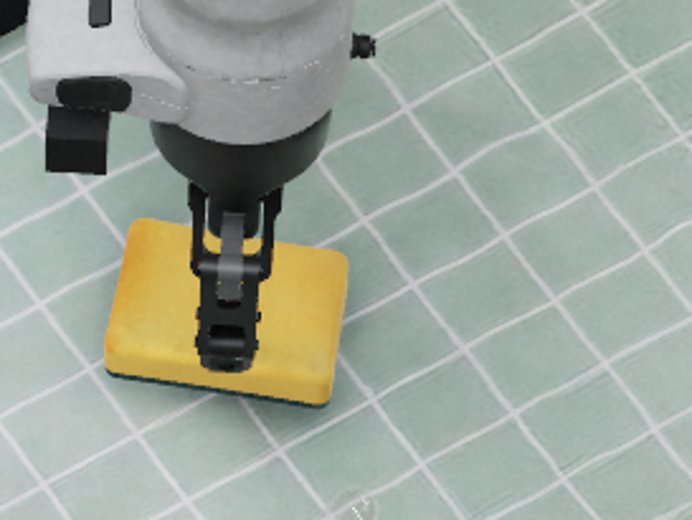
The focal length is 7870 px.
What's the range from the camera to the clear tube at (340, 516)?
Around 3.33 m.

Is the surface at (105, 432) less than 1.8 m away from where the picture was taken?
No.

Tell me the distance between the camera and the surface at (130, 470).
Looks like 3.36 m.

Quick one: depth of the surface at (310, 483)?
Looks like 3.36 m.

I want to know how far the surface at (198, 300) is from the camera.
Looks like 3.38 m.

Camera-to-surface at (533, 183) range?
Estimated at 3.45 m.

